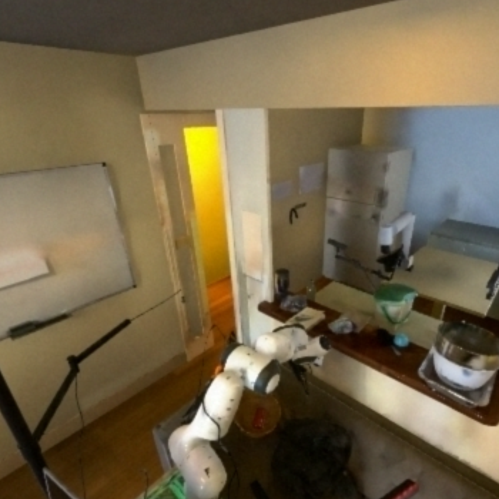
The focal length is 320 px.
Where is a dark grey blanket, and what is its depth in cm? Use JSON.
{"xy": [307, 455], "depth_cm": 159.8}
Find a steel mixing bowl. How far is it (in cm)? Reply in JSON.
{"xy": [448, 344], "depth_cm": 126.6}
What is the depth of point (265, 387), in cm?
99.6
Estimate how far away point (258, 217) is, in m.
1.767
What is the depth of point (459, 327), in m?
1.418
